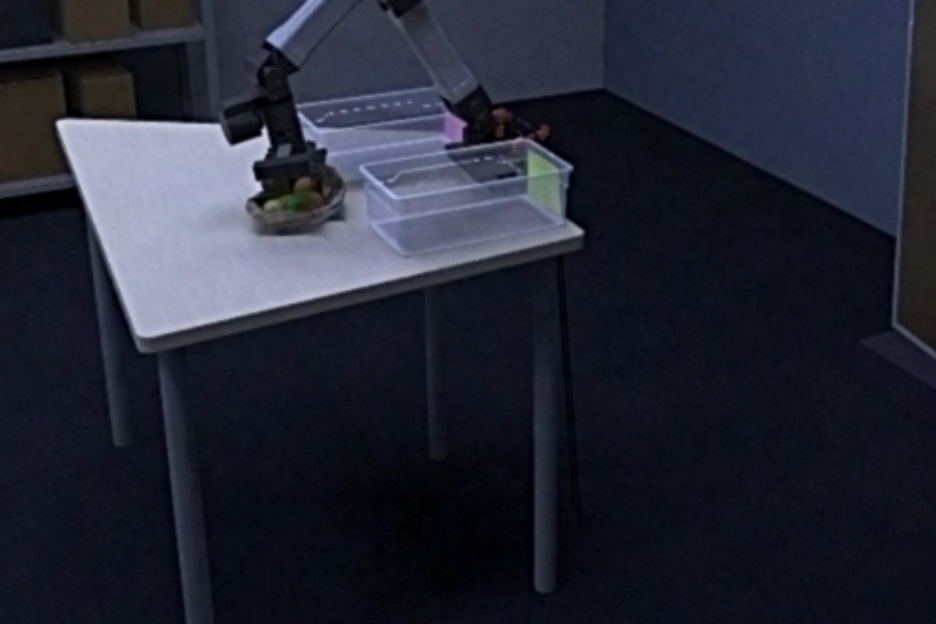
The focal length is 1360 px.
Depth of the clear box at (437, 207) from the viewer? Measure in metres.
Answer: Around 2.18 m.
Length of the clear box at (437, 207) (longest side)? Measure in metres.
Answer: 0.34 m end to end.
